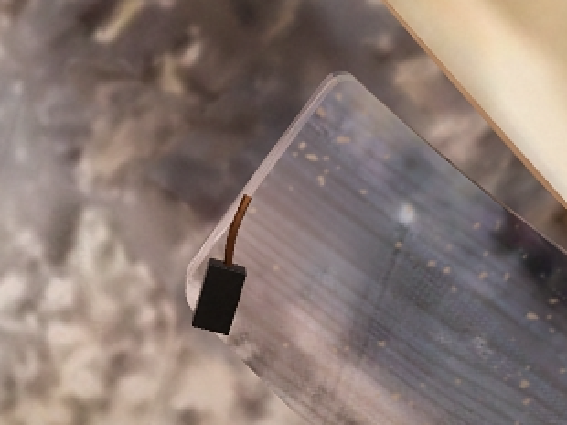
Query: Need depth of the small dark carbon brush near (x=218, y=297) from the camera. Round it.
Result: 27 centimeters
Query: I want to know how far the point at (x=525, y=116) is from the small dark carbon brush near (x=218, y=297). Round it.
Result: 8 centimeters
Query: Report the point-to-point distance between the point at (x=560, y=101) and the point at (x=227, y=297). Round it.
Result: 9 centimeters
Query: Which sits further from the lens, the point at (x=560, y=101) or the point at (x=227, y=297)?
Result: the point at (x=227, y=297)
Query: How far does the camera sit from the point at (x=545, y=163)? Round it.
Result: 22 centimeters
